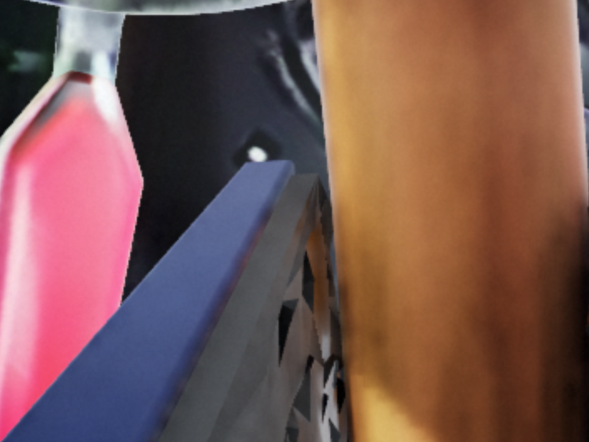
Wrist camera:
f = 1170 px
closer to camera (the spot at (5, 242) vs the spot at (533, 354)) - The spot at (533, 354).
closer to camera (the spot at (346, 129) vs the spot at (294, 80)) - The spot at (346, 129).
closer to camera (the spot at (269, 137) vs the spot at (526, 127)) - The spot at (526, 127).
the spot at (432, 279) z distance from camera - 71mm.
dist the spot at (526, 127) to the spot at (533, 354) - 14mm.
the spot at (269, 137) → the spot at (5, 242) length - 99mm.
